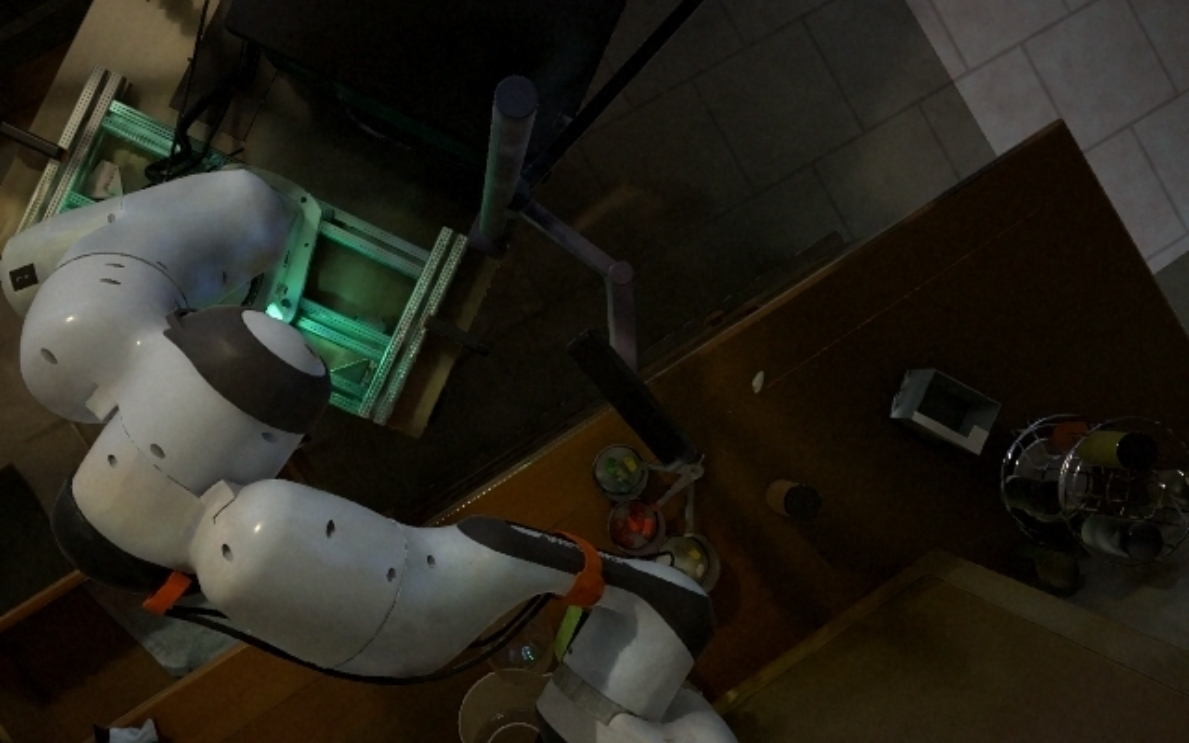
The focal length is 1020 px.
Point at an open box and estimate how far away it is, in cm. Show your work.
Location: (966, 424)
Opposite edges: (899, 388), (988, 432)
Apparent span = √((988 − 899)² + (432 − 388)²) = 99 px
True span ≈ 12.3 cm
Distance from the camera = focal length × true span ÷ apparent span = 1020 × 12.3 ÷ 99 = 126.7 cm
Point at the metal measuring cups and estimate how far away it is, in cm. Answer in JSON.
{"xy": [602, 487], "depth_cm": 128.4}
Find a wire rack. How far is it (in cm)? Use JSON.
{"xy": [1046, 456], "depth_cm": 136.5}
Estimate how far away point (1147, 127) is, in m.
2.366
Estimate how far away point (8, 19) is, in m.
1.599
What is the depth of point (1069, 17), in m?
2.343
